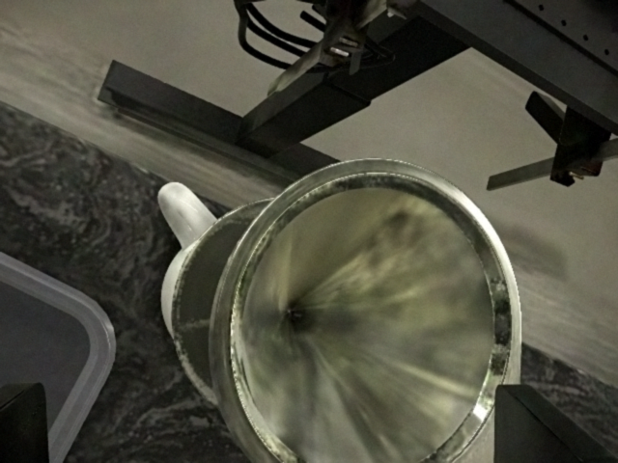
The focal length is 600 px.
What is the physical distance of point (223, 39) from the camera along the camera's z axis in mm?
1260

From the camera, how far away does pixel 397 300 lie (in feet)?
0.767

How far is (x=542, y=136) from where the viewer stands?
5.232 ft

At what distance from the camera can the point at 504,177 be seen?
701 millimetres

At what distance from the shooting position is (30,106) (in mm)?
1109

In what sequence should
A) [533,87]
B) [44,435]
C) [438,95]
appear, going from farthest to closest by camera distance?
[533,87], [438,95], [44,435]

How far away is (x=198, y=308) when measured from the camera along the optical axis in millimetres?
247

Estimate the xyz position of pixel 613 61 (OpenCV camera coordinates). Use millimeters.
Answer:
(262, -147, 516)

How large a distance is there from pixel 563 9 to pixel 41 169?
1.393ft

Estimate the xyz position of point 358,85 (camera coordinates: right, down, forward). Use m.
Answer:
(0.065, -0.191, 0.783)

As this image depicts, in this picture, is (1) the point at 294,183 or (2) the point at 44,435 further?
(1) the point at 294,183

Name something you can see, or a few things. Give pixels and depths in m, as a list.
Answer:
- coffee dripper stand (197, 316): 0.247 m

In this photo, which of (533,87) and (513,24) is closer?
(513,24)

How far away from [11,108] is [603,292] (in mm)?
1678

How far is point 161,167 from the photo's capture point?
1.198m

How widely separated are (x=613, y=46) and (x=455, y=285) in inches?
16.02

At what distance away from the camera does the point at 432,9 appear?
45.4 cm

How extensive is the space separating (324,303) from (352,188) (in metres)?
0.079
